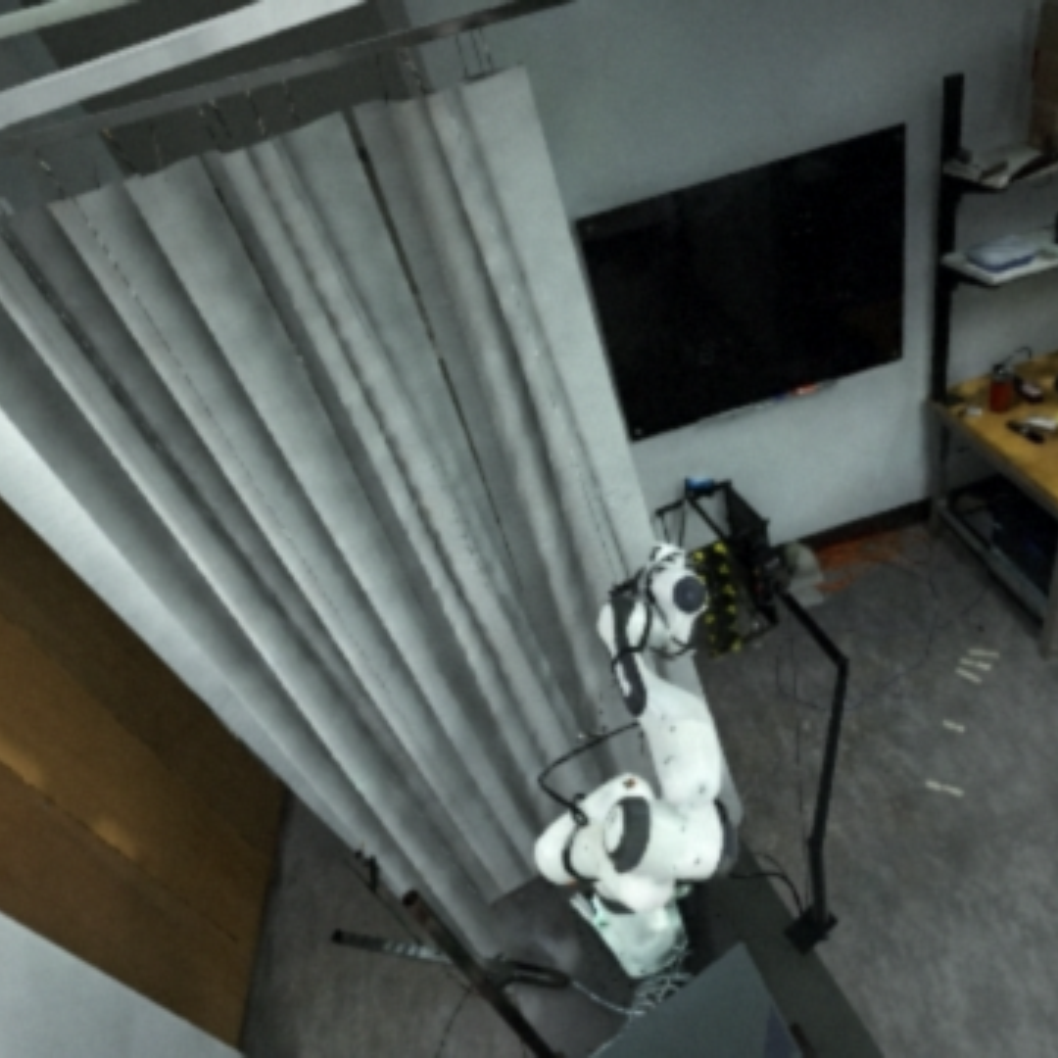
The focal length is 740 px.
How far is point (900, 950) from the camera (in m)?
2.302
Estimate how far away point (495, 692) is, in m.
1.803
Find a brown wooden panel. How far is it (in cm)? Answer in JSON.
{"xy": [36, 730], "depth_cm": 198.5}
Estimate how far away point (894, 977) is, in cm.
225.2
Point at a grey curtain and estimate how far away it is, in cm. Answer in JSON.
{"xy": [462, 697], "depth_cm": 190.4}
